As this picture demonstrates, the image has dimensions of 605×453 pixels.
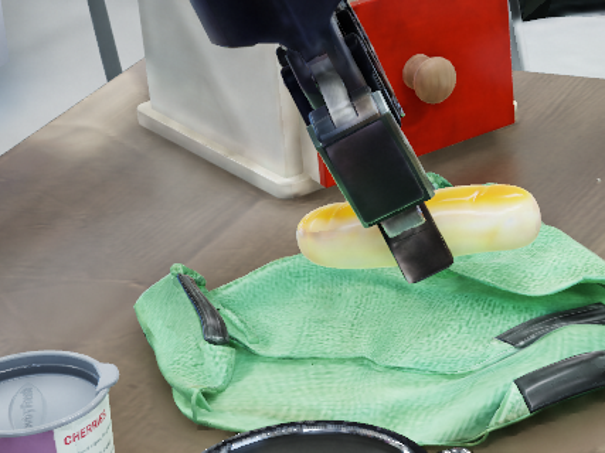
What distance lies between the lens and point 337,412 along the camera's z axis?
100.1cm

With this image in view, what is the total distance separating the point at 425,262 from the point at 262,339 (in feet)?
0.285

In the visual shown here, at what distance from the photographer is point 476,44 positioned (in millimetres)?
1217

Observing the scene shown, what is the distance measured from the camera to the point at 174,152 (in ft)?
4.195

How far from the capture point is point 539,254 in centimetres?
107.6

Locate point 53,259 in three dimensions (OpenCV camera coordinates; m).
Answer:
(-0.119, 0.016, 1.171)

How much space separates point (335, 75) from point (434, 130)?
10.62 inches

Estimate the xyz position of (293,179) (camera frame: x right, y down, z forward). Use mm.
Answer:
(-4, -23, 1207)

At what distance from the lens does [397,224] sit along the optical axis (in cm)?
99.3

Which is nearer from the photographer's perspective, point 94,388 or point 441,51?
point 94,388

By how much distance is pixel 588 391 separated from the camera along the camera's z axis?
0.985 m

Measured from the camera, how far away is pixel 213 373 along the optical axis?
103.3 centimetres

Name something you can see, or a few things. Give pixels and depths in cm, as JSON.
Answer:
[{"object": "bread roll", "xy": [482, 218], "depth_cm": 101.7}]

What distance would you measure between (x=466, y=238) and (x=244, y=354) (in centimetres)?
11.0

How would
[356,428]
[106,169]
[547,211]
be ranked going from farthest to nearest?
[106,169] > [547,211] > [356,428]

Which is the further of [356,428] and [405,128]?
[405,128]

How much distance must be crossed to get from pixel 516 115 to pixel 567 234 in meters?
0.142

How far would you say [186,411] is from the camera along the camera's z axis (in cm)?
101.2
